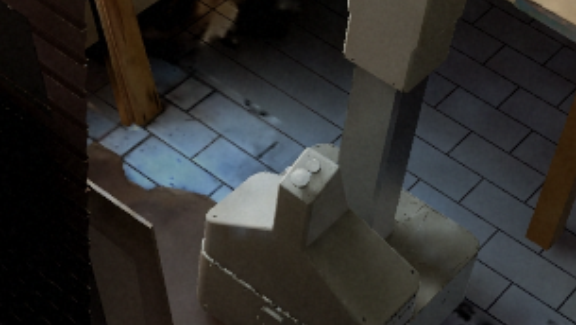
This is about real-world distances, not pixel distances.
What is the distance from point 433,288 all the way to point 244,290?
0.436 metres

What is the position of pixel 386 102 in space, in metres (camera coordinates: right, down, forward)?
(0.204, -0.123, 2.820)

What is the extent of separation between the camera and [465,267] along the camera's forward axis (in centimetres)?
318.9

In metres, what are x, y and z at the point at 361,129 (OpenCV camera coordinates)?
(0.158, -0.071, 2.916)

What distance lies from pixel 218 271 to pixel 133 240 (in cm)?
54.2

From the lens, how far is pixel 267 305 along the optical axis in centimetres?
305.6

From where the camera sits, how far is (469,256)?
319.9 centimetres

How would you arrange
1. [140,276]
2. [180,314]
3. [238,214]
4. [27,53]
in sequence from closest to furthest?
[27,53], [140,276], [238,214], [180,314]

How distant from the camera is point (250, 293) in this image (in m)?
3.077

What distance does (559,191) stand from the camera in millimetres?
3404

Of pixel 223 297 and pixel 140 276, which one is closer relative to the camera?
pixel 140 276

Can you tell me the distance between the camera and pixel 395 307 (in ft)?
9.642

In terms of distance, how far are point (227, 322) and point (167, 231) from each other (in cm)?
36.2

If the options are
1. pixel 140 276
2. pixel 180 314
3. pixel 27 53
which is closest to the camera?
pixel 27 53

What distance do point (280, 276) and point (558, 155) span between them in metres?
0.820

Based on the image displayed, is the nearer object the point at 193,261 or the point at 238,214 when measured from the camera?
the point at 238,214

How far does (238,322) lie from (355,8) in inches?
34.15

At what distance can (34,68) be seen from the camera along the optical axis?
2.334m

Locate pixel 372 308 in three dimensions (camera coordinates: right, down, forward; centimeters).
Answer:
(18.2, 31.4, 290.6)

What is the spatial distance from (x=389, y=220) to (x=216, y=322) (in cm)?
49.6

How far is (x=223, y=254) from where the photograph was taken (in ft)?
10.073

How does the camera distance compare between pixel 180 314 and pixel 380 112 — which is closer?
pixel 380 112

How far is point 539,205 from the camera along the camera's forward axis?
11.409 ft
